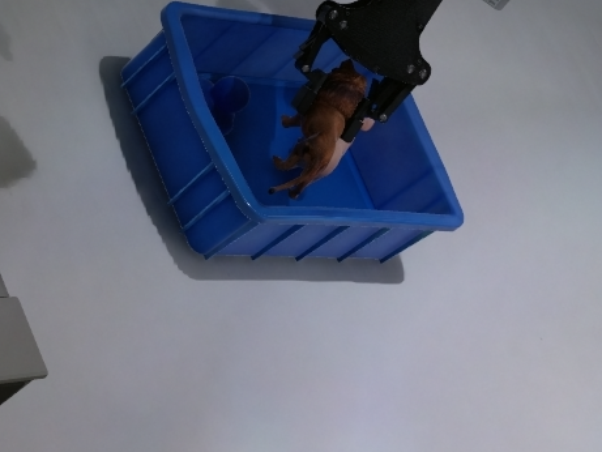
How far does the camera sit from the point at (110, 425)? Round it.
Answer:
1.5 m or so.
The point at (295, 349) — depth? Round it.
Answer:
It's 1.7 m away.
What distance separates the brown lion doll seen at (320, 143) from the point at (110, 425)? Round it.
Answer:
I get 0.3 m.
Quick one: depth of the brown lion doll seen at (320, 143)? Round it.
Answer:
Approximately 1.7 m.
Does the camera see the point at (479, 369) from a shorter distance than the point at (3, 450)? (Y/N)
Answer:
N
